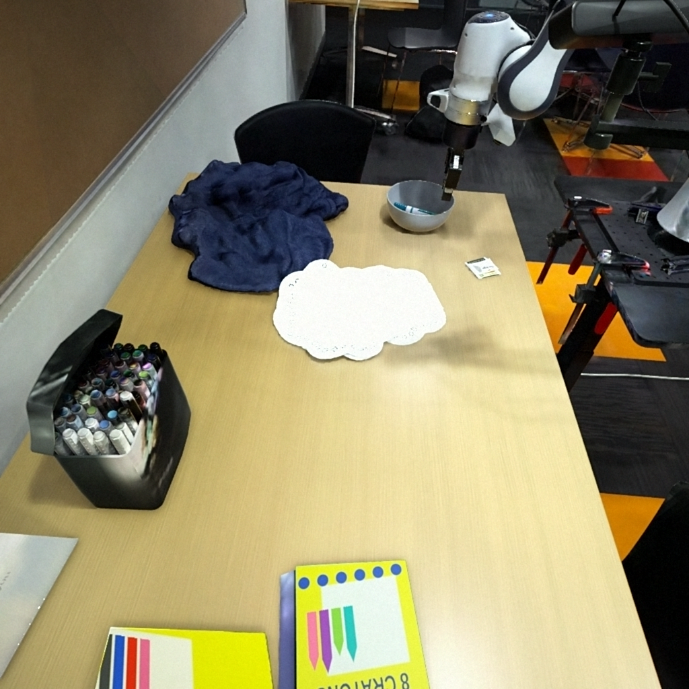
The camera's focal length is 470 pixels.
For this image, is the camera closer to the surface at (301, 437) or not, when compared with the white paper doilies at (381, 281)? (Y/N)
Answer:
Y
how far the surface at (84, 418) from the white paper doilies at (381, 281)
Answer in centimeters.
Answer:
Approximately 66.0 cm
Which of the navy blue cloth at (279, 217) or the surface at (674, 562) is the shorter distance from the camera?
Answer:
The surface at (674, 562)
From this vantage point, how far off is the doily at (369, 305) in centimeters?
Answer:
Approximately 99.5 cm
